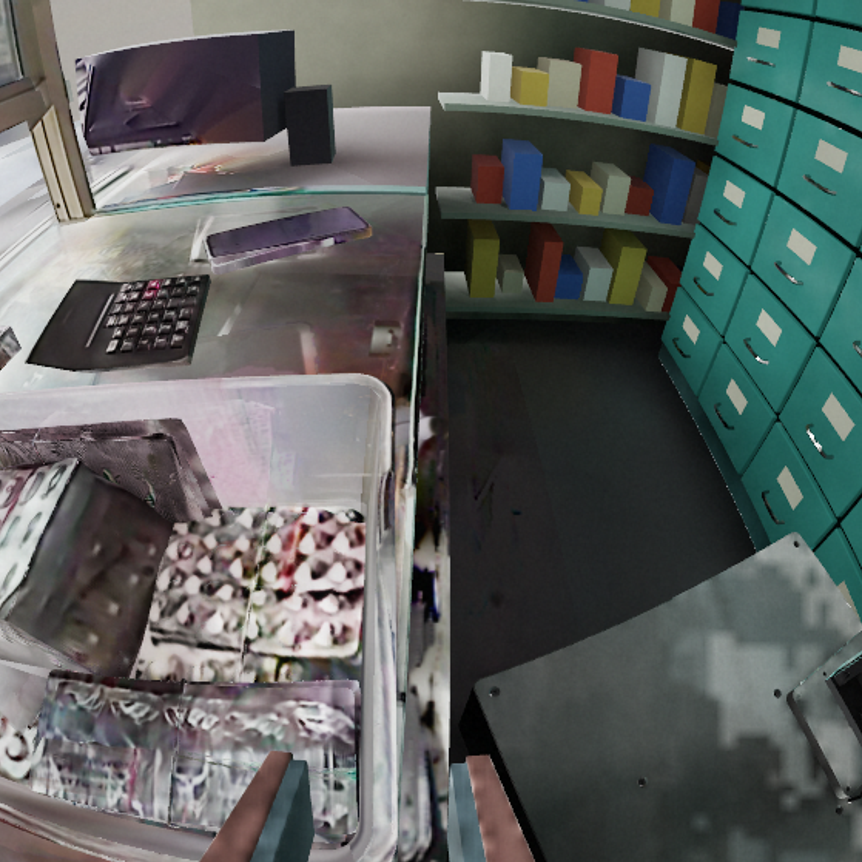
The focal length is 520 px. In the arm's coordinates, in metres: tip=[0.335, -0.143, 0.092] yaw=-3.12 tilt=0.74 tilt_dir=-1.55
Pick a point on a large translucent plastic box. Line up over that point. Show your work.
Large translucent plastic box: at (326, 415)
Going straight down, the gripper lands at: (382, 810)
Gap right in the image ≈ -0.026 m
Gap up in the image ≈ 0.136 m
Image right, in the arm's axes = (cos(yaw), sin(yaw)) = (cos(-3.12), sin(-3.12)) = (-1.000, -0.022)
Image up, in the arm's axes = (-sin(yaw), cos(yaw)) = (0.022, -1.000)
Move = gap right × image right + gap up × image up = -0.026 × (-1.000, -0.022) + 0.136 × (0.022, -1.000) = (0.029, -0.135) m
New position = tip + move = (0.335, -0.143) + (0.029, -0.135) = (0.364, -0.278) m
Length of the move = √(0.029² + (-0.135)²) = 0.138 m
Already lined up (within 0.02 m)? 0.138 ≥ 0.02, so no
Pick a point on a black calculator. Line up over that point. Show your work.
Black calculator: at (105, 315)
Going straight down, the gripper lands at: (382, 810)
Gap right in the image ≈ -0.250 m
Gap up in the image ≈ 0.331 m
Image right, in the arm's axes = (cos(yaw), sin(yaw)) = (cos(-3.12), sin(-3.12)) = (-1.000, -0.022)
Image up, in the arm's axes = (-sin(yaw), cos(yaw)) = (0.022, -1.000)
Move = gap right × image right + gap up × image up = -0.250 × (-1.000, -0.022) + 0.331 × (0.022, -1.000) = (0.257, -0.326) m
New position = tip + move = (0.335, -0.143) + (0.257, -0.326) = (0.592, -0.469) m
Length of the move = √(0.257² + (-0.326)²) = 0.415 m
Already lined up (within 0.02 m)? 0.415 ≥ 0.02, so no
